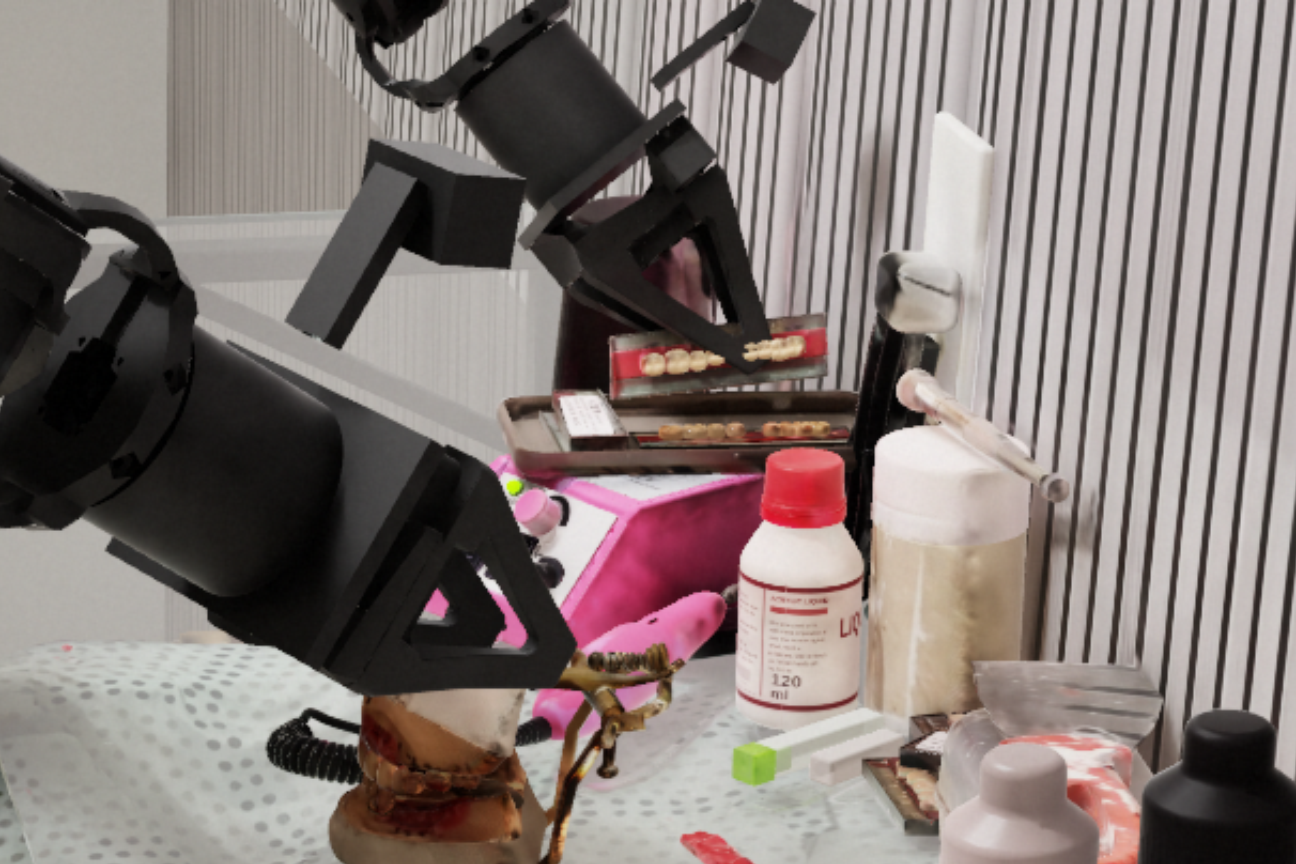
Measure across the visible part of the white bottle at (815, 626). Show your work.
Physical span ≈ 4.5 cm
Opposite edges: (737, 624), (861, 628)
Span in the image = √((861 − 737)² + (628 − 624)²) = 124 px
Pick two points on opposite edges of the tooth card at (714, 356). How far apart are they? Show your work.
Physical span ≈ 8.7 cm
Opposite edges: (609, 368), (827, 344)
Span in the image = √((827 − 609)² + (368 − 344)²) = 219 px
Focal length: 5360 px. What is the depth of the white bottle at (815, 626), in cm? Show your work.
Depth = focal length × physical span / span in the image = 5360 × 4.5 / 124 = 194.5 cm
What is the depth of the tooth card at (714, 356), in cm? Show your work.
Depth = focal length × physical span / span in the image = 5360 × 8.7 / 219 = 212.9 cm
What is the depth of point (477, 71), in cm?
207.9
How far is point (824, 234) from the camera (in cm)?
223.9
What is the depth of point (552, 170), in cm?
208.3
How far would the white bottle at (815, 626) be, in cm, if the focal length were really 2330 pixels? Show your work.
Depth = focal length × physical span / span in the image = 2330 × 4.5 / 124 = 84.6 cm
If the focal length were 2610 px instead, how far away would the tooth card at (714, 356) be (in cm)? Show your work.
Depth = focal length × physical span / span in the image = 2610 × 8.7 / 219 = 103.7 cm
